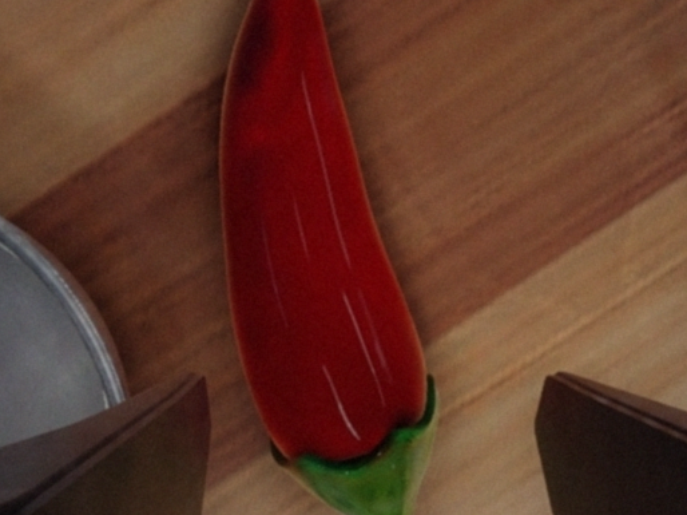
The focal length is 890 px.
Q: Am I right that pixel [412, 163] is closer to the camera than the red pepper at [328, 315], or not?
A: No.
Q: what is distance of pixel [213, 372] to the camera
(in mm)
A: Seen from the camera, pixel [213, 372] lies at a depth of 158mm.
Q: Estimate depth: pixel [652, 40]. (in mm)
A: In camera coordinates, pixel [652, 40] has a depth of 155mm.
Q: At what distance from the camera does pixel [554, 376] appear? (in mm)
A: The camera is separated from pixel [554, 376] by 116mm.
Q: Quick one: depth of pixel [519, 208]? (in mm)
A: Along the camera's viewing axis, pixel [519, 208] is 157mm out.
